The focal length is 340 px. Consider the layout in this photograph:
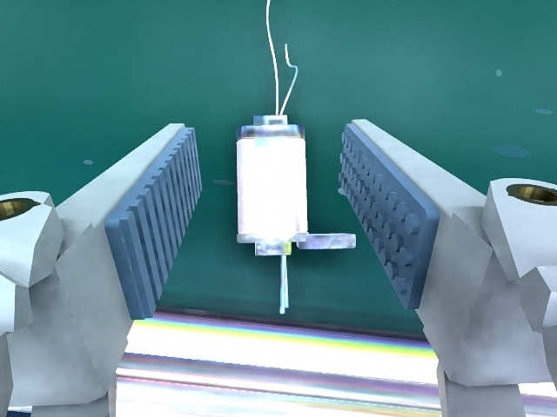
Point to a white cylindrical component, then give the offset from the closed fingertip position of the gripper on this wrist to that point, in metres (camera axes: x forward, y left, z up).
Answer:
(278, 168), offset (0.016, -0.003, -0.002)

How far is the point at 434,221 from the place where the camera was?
49mm

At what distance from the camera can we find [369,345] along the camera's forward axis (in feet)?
0.41

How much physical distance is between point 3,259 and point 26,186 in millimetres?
130

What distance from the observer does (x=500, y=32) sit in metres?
0.14

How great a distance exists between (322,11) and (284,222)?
3.59 inches

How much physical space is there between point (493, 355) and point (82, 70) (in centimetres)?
16.1

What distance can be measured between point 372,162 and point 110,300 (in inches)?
2.17

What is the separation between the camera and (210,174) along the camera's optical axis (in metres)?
0.14

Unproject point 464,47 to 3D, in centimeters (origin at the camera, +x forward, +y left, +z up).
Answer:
(14.1, -7.7, 6.7)

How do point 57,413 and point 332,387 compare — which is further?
point 332,387

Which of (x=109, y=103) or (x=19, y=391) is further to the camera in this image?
(x=109, y=103)

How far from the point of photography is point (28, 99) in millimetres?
137

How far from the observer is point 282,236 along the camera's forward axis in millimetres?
116

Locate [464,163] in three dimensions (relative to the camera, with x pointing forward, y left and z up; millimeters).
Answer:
(138, -76, 18)

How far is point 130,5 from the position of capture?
0.456ft

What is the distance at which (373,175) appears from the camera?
0.225 feet
